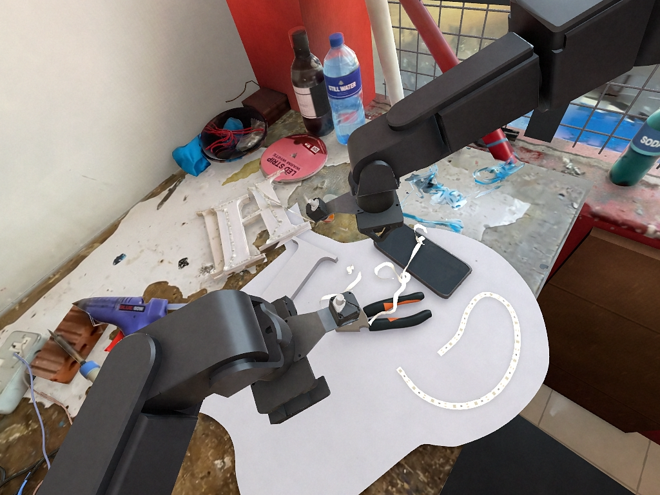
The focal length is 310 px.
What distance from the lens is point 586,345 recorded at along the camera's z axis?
2.965ft

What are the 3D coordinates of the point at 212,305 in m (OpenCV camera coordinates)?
(-0.093, 0.046, 0.243)

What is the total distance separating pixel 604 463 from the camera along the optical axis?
43.01 inches

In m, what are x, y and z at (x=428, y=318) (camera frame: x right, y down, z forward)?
(0.160, 0.116, 0.499)

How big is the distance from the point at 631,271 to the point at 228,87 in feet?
3.547

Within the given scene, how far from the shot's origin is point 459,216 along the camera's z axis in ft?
2.011

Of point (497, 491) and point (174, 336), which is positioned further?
point (497, 491)

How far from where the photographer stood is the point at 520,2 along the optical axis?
0.295m

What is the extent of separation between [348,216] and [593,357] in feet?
2.911

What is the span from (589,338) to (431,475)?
76.7 cm

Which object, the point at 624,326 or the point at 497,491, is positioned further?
the point at 497,491

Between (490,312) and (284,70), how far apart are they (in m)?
0.777

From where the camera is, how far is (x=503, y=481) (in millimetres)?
940

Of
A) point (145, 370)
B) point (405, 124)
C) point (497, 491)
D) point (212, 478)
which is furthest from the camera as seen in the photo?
point (497, 491)

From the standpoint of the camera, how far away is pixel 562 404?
3.962ft

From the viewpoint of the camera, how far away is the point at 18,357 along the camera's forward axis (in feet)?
1.890

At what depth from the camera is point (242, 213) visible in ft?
2.407
